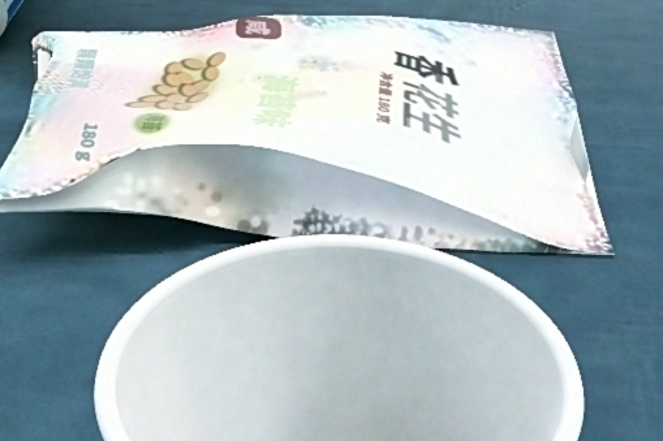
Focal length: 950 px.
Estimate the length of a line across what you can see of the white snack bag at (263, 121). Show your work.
True span ~ 20.5 cm
Edges: (30, 105), (584, 144)
Span in pixels = sqrt((584 - 30)**2 + (144 - 105)**2) = 555 px
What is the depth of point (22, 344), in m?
0.28
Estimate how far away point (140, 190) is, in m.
0.31
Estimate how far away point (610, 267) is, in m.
0.32
